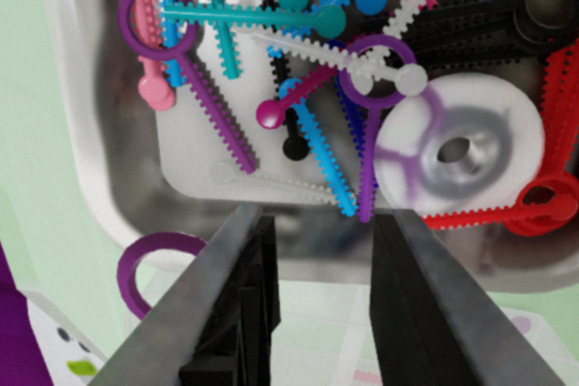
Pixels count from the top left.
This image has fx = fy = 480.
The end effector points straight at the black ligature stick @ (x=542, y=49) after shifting 0.074 m right and 0.040 m up.
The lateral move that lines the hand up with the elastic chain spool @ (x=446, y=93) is 0.043 m right.
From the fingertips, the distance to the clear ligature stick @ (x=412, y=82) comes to 0.098 m.
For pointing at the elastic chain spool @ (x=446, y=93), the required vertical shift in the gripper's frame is up.
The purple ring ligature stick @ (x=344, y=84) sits 0.168 m from the camera.
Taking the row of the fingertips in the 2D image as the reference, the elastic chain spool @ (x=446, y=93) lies above it.
